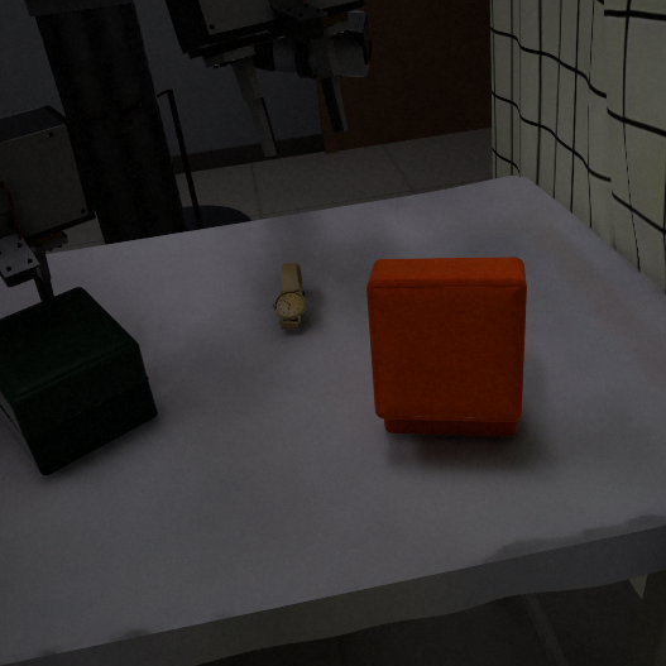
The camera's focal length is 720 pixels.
Query: Which is nearest the camera out of the orange watch box located at <464, 379> and the green watch box located at <82, 401>?
Result: The orange watch box.
Query: Based on this photo, what's the distance between the orange watch box located at <464, 379> and the green watch box located at <82, 401>? Give it in centimetres. Write numbers in words.
Result: Twenty-nine centimetres.
Query: Find the depth of the point at <316, 397>. Give it in centimetres. Write numbers in words.
Result: Sixty-two centimetres.
Query: How far would I have to move to get from the point at <537, 216> to the point at <3, 454> in a straight line? Give it in centimetres. Write numbers in words.
Result: Sixty-one centimetres.
Query: I'd like the distance from the camera to the point at <381, 660>. Give it in centimetres. Write numbers in words.
Result: One hundred twenty centimetres.
Query: Estimate the distance between the camera and the point at <537, 216>. Give it in centimetres. Write numbers in words.
Result: Eighty-four centimetres.
